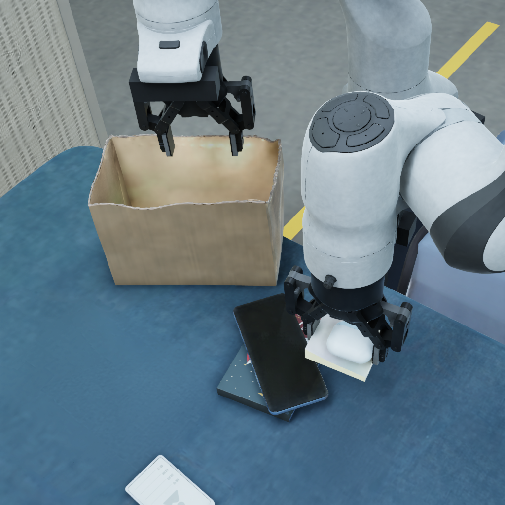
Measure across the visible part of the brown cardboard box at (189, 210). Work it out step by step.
Real span: about 24.7 cm
Edges: (89, 210), (283, 210)
Span in pixels = 283 - 89 = 194 px
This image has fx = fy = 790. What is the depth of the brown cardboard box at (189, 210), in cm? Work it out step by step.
Depth = focal length * real span / span in pixels = 790 * 24.7 / 194 = 100.6 cm
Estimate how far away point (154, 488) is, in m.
0.888
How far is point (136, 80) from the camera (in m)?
0.816
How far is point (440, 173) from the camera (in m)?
0.661
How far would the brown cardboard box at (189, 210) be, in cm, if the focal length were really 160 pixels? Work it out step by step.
Depth = focal length * real span / span in pixels = 160 * 24.7 / 194 = 20.4 cm
